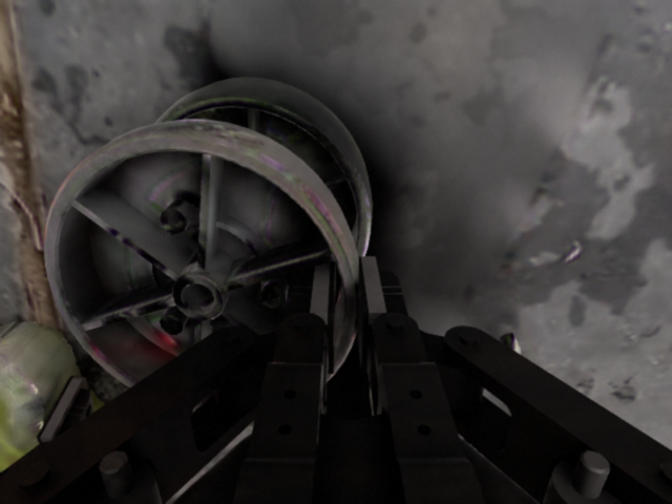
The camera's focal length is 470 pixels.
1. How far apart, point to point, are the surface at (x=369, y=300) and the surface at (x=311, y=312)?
Straight line: 18 millimetres.
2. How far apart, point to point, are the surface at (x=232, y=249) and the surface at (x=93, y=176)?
Straight line: 51 millimetres.
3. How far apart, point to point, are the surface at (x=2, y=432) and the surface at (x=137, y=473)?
Straight line: 205 millimetres.
